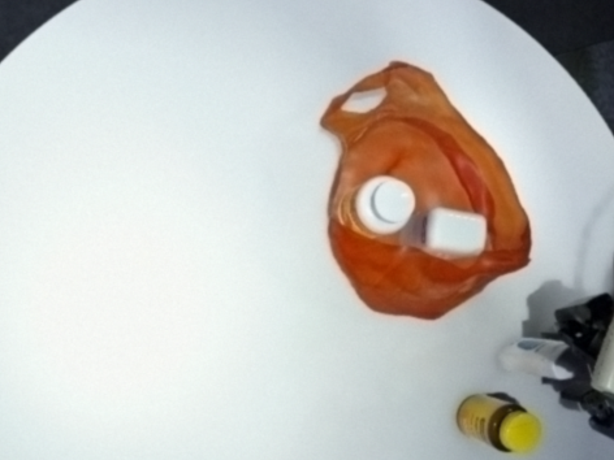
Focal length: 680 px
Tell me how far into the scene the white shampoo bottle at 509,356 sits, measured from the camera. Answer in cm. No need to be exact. 69 centimetres from the camera.
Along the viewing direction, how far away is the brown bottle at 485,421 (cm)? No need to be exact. The brown bottle at 485,421 sits about 64 centimetres away.
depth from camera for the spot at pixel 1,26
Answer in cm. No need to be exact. Depth: 162 centimetres.
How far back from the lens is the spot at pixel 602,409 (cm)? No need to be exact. That's 58 centimetres.
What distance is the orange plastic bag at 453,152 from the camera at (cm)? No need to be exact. Looks like 69 centimetres.
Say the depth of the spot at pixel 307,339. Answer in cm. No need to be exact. Somewhere near 68 centimetres.
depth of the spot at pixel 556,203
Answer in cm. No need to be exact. 76 centimetres.
